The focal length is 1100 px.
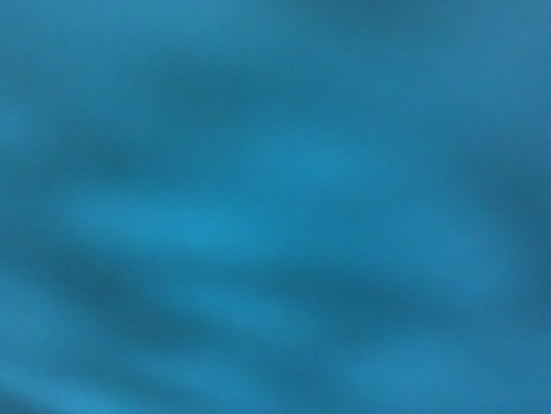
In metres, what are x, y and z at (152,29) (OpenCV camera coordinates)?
(-0.100, -0.145, 0.894)

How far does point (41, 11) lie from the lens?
2.938 ft

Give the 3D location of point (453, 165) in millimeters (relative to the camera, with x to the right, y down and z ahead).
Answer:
(159, -38, 986)

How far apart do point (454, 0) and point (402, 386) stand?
0.675 metres

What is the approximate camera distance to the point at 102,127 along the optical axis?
1.015m

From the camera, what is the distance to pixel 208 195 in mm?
1084

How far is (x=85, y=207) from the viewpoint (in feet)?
3.720

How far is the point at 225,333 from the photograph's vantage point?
1327 millimetres

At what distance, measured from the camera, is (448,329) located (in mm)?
1238

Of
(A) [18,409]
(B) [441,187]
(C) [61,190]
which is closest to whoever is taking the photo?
(B) [441,187]

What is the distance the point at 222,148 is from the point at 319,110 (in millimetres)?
113

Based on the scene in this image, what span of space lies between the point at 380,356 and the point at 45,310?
412 mm

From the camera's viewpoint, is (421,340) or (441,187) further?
(421,340)

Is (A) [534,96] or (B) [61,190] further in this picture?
(B) [61,190]

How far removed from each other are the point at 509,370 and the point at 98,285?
1.618 feet

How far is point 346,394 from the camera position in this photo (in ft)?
4.661

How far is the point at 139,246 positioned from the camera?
3.887 ft

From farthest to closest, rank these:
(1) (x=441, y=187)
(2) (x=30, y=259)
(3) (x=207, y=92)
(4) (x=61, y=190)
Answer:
1. (2) (x=30, y=259)
2. (4) (x=61, y=190)
3. (1) (x=441, y=187)
4. (3) (x=207, y=92)

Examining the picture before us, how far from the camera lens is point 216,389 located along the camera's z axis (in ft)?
4.806

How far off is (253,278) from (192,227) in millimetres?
109

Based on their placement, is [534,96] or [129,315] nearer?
[534,96]

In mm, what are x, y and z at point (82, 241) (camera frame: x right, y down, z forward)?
(-210, 37, 1193)

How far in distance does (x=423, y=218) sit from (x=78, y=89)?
0.349 metres
